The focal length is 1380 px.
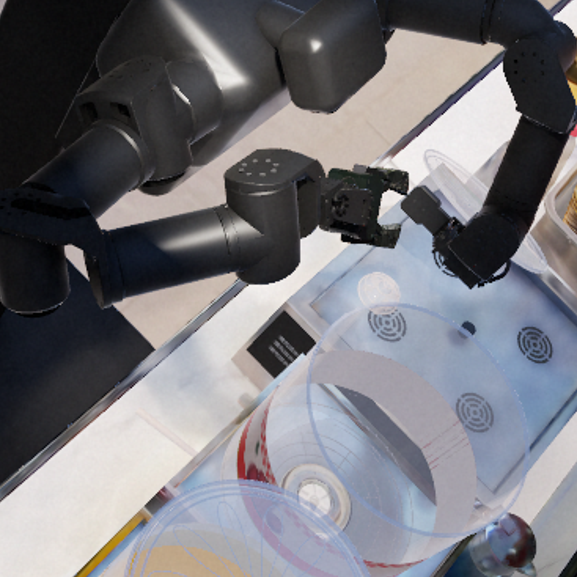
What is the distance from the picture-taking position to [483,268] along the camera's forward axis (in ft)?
6.548

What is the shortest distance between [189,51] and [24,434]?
1.155 metres

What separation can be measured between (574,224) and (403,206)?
0.488m

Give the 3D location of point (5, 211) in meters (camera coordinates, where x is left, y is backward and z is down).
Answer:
(0.292, -1.431, -0.079)

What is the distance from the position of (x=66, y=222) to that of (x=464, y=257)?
0.760m

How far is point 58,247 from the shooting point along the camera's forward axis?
145.8cm

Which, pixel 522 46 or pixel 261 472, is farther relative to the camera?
pixel 522 46

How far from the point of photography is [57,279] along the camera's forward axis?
4.824 feet

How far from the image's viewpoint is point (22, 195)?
1.454 m

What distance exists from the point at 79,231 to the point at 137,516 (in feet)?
1.566

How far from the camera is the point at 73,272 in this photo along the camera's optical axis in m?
2.887

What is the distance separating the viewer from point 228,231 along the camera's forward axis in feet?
4.835

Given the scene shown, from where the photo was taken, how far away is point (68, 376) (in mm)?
2765

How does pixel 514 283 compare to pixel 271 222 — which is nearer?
pixel 271 222

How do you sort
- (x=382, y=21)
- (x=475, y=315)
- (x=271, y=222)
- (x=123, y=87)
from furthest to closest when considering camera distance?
(x=475, y=315), (x=382, y=21), (x=123, y=87), (x=271, y=222)

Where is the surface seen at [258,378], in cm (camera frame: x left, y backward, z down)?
(4.9, -226.3, 14.7)

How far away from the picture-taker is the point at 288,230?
1.493 m

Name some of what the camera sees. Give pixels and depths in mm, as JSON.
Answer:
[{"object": "clear round tub", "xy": [431, 441], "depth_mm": 1867}]
